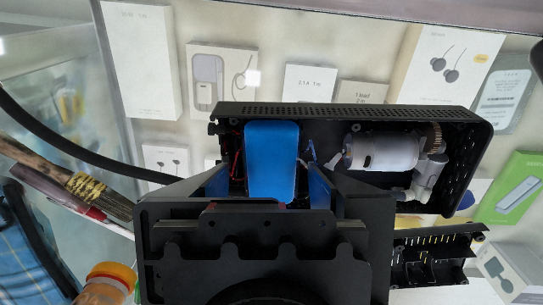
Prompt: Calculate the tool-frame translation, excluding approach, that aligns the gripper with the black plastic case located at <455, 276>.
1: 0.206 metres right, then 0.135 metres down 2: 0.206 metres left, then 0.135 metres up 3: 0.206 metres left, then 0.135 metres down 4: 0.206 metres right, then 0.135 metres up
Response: 1: 0.206 metres right, then 0.135 metres down

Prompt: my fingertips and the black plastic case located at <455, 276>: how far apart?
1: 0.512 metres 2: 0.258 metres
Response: 2: 0.258 metres

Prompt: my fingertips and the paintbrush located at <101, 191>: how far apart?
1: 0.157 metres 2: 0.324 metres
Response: 1: 0.157 metres

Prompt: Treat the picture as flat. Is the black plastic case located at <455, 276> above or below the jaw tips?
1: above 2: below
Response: 2: below

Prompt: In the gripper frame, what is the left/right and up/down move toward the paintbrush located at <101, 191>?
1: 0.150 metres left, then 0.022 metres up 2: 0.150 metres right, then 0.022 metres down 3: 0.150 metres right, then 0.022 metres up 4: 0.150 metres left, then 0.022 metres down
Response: 4: 0.150 metres left, then 0.022 metres down

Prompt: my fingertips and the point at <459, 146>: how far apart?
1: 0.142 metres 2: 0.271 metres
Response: 1: 0.142 metres

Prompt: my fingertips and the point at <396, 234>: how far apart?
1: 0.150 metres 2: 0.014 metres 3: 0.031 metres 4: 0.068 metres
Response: 1: 0.150 metres

